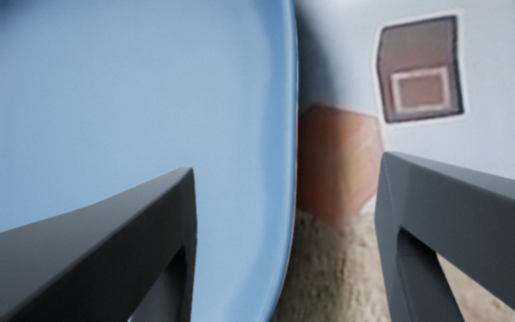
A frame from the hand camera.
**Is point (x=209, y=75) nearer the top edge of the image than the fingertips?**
yes

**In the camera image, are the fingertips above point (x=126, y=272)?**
yes

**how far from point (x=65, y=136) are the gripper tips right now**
roughly 109 mm

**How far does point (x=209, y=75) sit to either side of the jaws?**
left: 19 mm

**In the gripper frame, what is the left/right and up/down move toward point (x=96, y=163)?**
left: 56 mm, then down: 32 mm

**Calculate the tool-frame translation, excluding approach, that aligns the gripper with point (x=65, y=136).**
left: 68 mm, then down: 27 mm

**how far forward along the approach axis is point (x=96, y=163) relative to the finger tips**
roughly 70 mm

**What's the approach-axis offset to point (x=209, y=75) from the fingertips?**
roughly 70 mm

